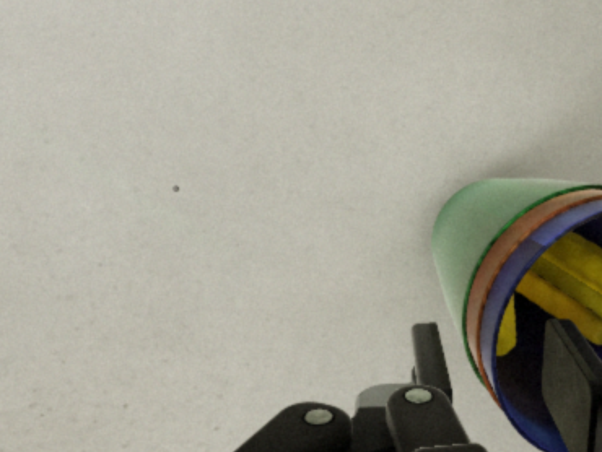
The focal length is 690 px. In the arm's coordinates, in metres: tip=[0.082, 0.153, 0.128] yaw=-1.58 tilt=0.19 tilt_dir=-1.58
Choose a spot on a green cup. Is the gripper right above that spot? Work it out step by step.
Green cup: pixel (454, 260)
Going straight down, the gripper lands at: (389, 234)
Offset right in the image ≈ 0.009 m
Offset up in the image ≈ 0.006 m, ignoring height (the point only appears below the landing spot because of the viewpoint)
Image right, in the arm's axes = (cos(yaw), sin(yaw)) = (cos(-1.58), sin(-1.58)) = (-0.009, -1.000)
Image up, in the arm's axes = (-sin(yaw), cos(yaw)) = (1.000, -0.009)
Move = offset right * image right + offset up * image up = 0.009 * (-0.009, -1.000) + 0.006 * (1.000, -0.009) = (0.006, -0.009) m
Target = tip + move = (0.082, 0.153) + (0.006, -0.009) = (0.088, 0.144) m
Distance to move = sqrt(0.006^2 + (-0.009)^2) = 0.011 m
Lined up (within 0.02 m)? 0.011 < 0.02, so yes
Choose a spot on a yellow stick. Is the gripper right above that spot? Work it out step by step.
Yellow stick: pixel (578, 288)
Going straight down, the gripper lands at: (389, 234)
Offset right in the image ≈ 0.055 m
Offset up in the image ≈ -0.007 m
Image right, in the arm's axes = (cos(yaw), sin(yaw)) = (cos(-1.58), sin(-1.58)) = (-0.009, -1.000)
Image up, in the arm's axes = (-sin(yaw), cos(yaw)) = (1.000, -0.009)
Move = offset right * image right + offset up * image up = 0.055 * (-0.009, -1.000) + (-0.007) * (1.000, -0.009) = (-0.007, -0.055) m
Target = tip + move = (0.082, 0.153) + (-0.007, -0.055) = (0.075, 0.098) m
Distance to move = sqrt((-0.007)^2 + (-0.055)^2) = 0.055 m
Lined up (within 0.02 m)? 0.055 >= 0.02, so no
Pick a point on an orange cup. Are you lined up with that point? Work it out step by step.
Orange cup: pixel (503, 246)
Going straight down, the gripper lands at: (389, 234)
Offset right in the image ≈ 0.013 m
Offset up in the image ≈ 0.020 m
Image right, in the arm's axes = (cos(yaw), sin(yaw)) = (cos(-1.58), sin(-1.58)) = (-0.009, -1.000)
Image up, in the arm's axes = (-sin(yaw), cos(yaw)) = (1.000, -0.009)
Move = offset right * image right + offset up * image up = 0.013 * (-0.009, -1.000) + 0.020 * (1.000, -0.009) = (0.020, -0.013) m
Target = tip + move = (0.082, 0.153) + (0.020, -0.013) = (0.102, 0.140) m
Distance to move = sqrt(0.020^2 + (-0.013)^2) = 0.024 m
Lined up (within 0.02 m)? 0.024 >= 0.02, so no
